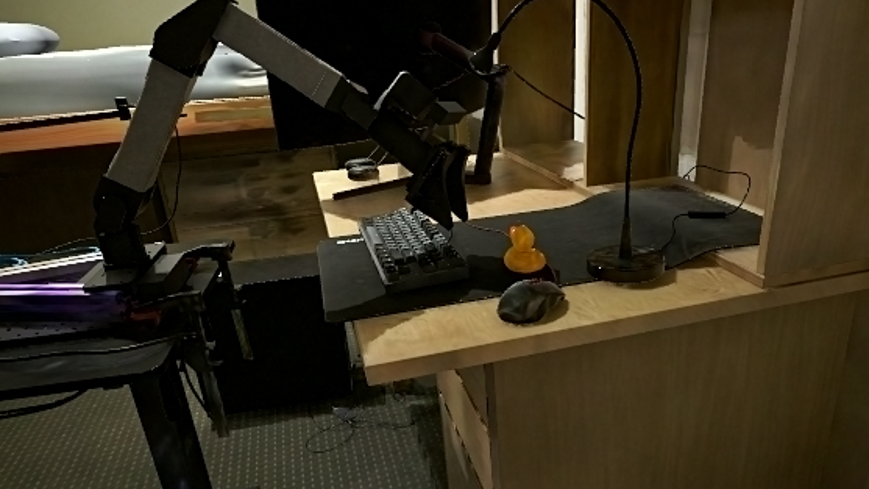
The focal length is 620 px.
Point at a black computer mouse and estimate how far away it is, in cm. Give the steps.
Position in the image: (518, 311)
Endpoints: (512, 284), (542, 317)
Size in pixels = sqrt((542 - 512)^2 + (317 - 284)^2) = 45 px
True size: about 6.2 cm
Depth = focal length * true size / size in pixels = 620 * 6.2 / 45 = 85.4 cm
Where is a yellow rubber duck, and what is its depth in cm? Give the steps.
Position in the image: (531, 263)
Endpoints: (510, 232), (531, 271)
Size in pixels = sqrt((531 - 510)^2 + (271 - 232)^2) = 44 px
True size: about 7.4 cm
Depth = focal length * true size / size in pixels = 620 * 7.4 / 44 = 104.3 cm
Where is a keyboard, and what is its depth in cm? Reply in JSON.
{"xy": [411, 252], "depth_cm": 101.8}
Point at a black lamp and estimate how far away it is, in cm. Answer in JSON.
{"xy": [634, 261], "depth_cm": 94.8}
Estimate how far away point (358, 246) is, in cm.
115.9
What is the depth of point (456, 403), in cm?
114.1
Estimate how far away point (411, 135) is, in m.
0.99
